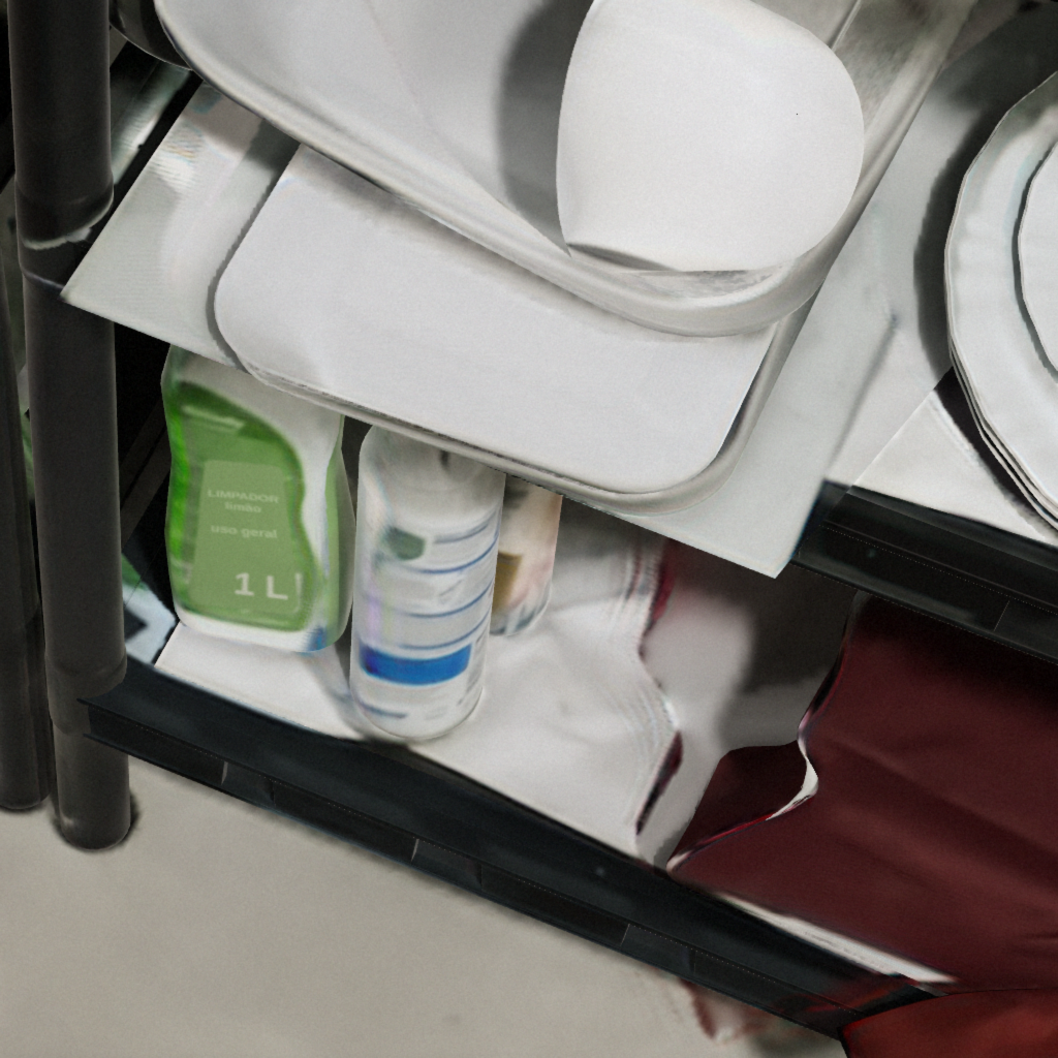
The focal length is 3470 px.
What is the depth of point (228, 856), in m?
1.677
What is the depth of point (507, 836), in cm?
153.3
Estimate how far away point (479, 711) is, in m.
1.559
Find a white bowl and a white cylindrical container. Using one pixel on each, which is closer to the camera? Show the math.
White bowl: at (706, 86), depth ≈ 115.0 cm
White cylindrical container: at (425, 629), depth ≈ 146.9 cm
Comparison: 115.0 < 146.9
Closer to the camera: white bowl
